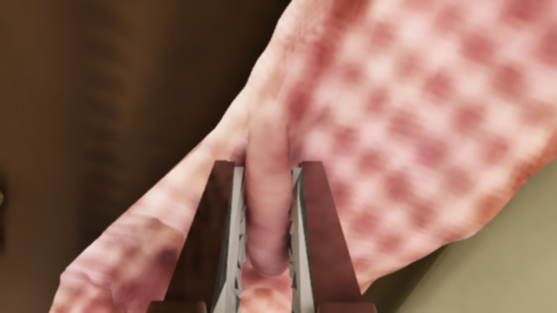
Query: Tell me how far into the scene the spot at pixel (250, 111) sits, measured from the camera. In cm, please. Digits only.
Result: 8.7
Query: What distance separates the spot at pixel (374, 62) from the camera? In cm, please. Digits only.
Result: 8.4
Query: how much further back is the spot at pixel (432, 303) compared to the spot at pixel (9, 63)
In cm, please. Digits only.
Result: 10.8
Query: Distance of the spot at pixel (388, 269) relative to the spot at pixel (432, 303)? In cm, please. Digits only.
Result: 14.0
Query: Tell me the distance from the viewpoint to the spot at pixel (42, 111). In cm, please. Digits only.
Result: 12.4
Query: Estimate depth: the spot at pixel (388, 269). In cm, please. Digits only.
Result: 10.6
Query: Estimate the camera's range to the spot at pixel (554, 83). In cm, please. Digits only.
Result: 7.8
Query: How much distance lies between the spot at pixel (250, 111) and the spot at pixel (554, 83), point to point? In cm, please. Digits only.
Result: 6.1
